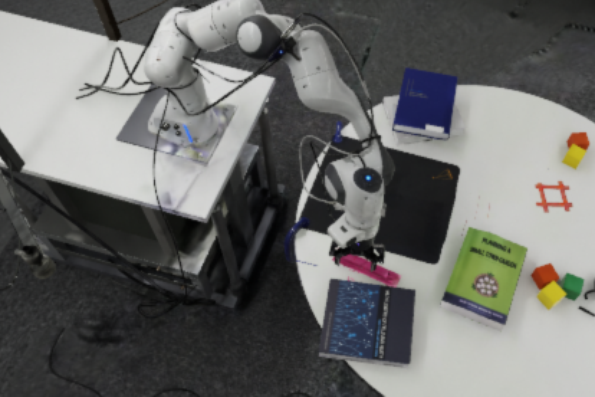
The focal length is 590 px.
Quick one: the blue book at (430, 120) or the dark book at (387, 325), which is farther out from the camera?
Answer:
The blue book.
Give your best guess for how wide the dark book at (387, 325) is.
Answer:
24 cm.
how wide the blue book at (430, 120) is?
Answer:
19 cm.
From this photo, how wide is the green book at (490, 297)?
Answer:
18 cm.
